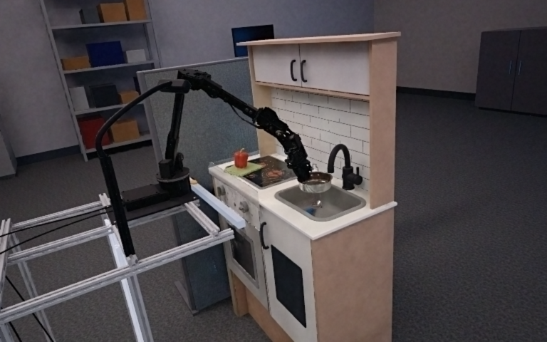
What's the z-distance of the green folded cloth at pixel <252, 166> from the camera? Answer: approx. 54.0 inches
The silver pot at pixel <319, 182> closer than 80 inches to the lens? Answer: yes
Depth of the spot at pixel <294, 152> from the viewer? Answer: approx. 40.8 inches
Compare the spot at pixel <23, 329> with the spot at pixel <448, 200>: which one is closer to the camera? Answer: the spot at pixel <23, 329>
